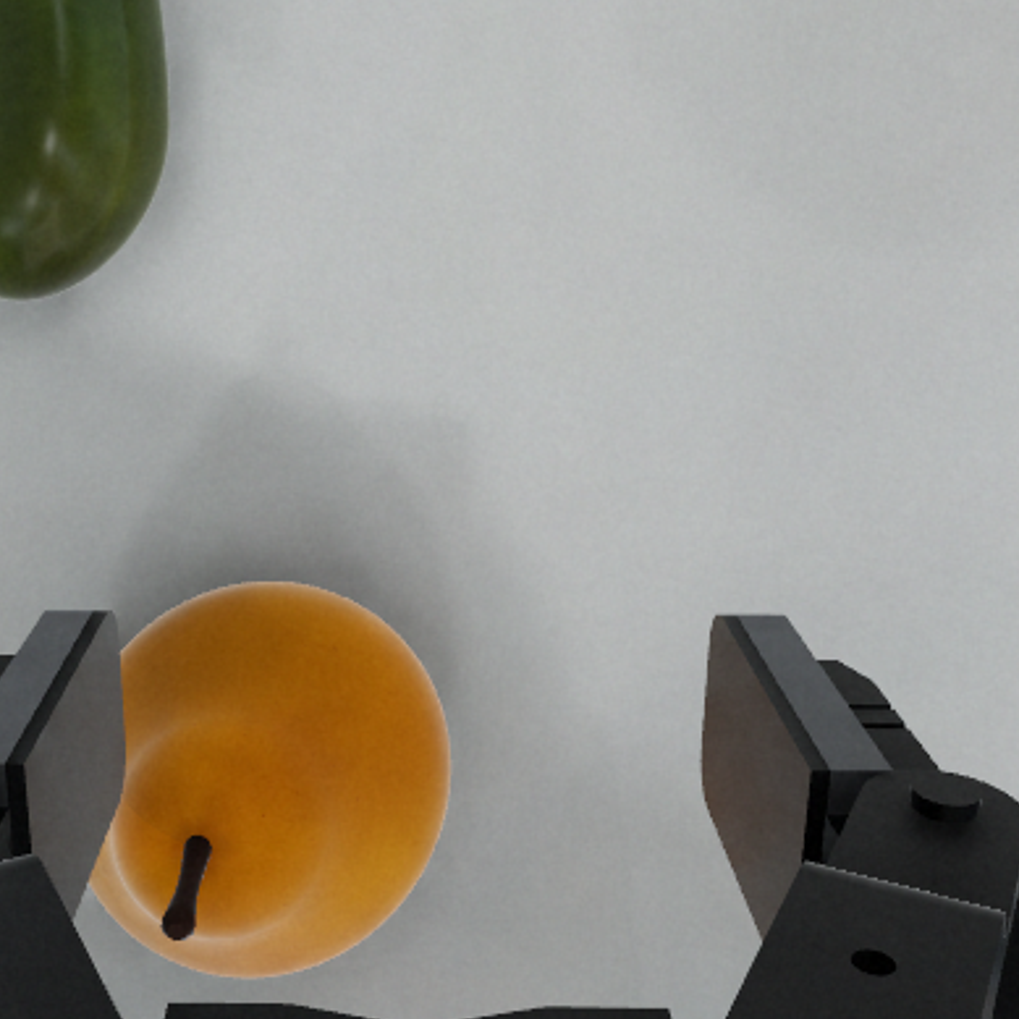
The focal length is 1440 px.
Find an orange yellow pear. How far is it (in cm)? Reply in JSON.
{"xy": [297, 865], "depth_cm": 21.3}
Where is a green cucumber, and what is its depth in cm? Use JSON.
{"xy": [19, 121], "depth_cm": 23.3}
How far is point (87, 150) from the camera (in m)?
0.237
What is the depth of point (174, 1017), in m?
0.088
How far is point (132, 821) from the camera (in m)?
0.210
